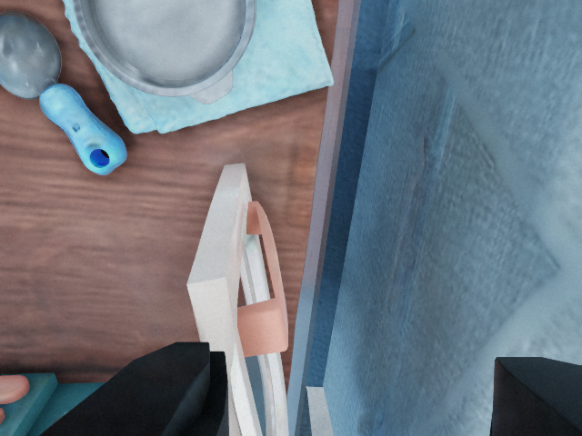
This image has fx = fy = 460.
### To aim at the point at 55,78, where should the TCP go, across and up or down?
left by 0.130 metres and up by 0.074 metres

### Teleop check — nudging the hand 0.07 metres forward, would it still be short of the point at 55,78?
yes

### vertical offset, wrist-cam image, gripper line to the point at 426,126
up by 0.055 metres

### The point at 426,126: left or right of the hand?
right

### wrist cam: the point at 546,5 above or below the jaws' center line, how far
up by 0.107 metres

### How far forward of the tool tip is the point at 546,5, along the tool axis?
around 0.167 metres

